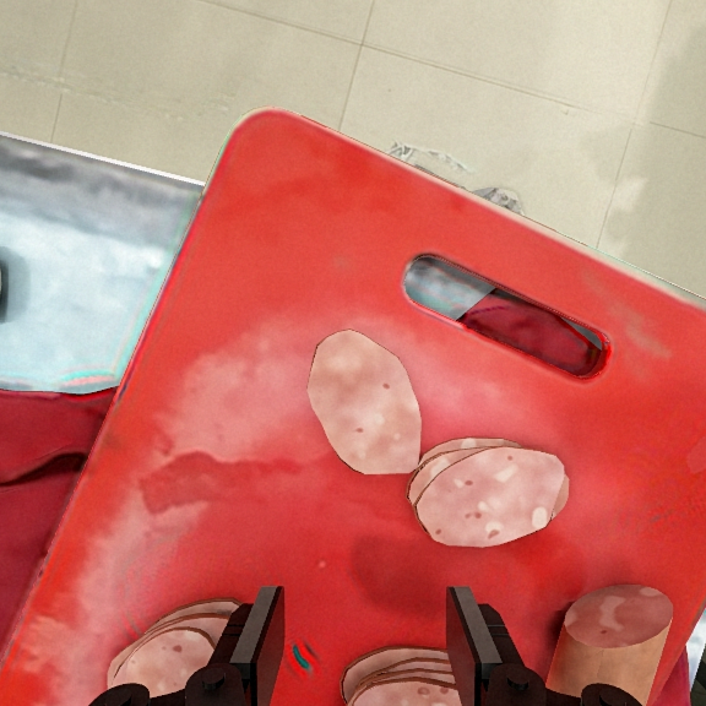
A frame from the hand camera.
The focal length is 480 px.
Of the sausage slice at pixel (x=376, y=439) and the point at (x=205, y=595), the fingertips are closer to the sausage slice at pixel (x=376, y=439).
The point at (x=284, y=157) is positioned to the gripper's left.
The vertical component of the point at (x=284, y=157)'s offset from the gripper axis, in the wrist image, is 16 centimeters up.
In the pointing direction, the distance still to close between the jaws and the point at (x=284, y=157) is 5 centimeters.
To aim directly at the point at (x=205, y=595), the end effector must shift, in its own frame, down.
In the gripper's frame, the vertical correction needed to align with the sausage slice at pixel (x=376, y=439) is 5 centimeters up.
